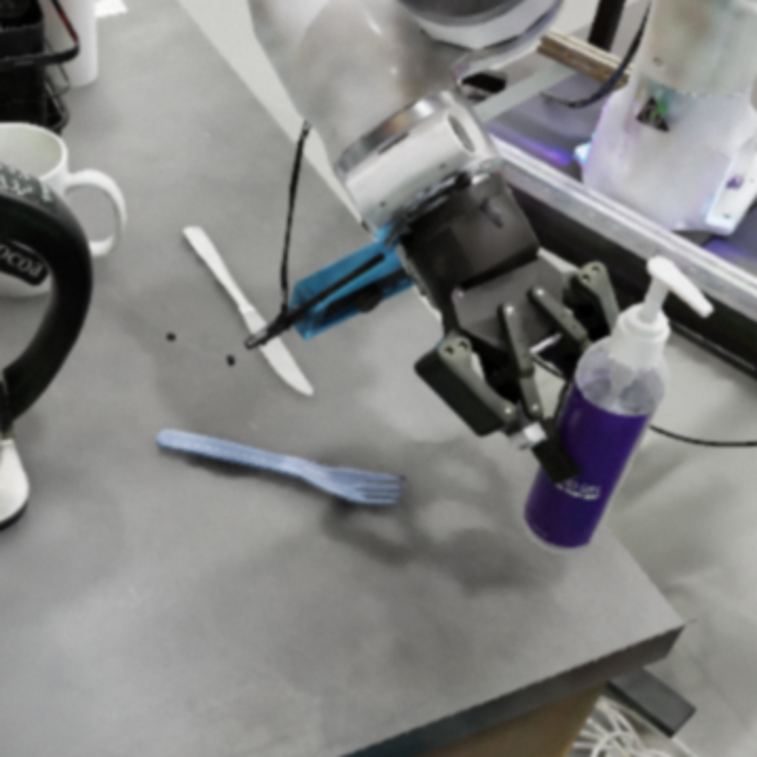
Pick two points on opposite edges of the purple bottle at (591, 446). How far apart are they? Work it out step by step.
True span ≈ 4.5 cm
Edge pixels: (558, 430), (630, 465)
Apparent span = sqrt((630 - 558)^2 + (465 - 430)^2) = 80 px
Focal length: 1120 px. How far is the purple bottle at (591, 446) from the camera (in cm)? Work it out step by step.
Depth = focal length * true span / apparent span = 1120 * 4.5 / 80 = 63.0 cm
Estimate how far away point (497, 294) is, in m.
0.64
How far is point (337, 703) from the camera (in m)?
0.65
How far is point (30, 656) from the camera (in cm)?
66.5
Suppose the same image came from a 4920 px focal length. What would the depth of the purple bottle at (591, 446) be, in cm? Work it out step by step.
Depth = focal length * true span / apparent span = 4920 * 4.5 / 80 = 276.8 cm
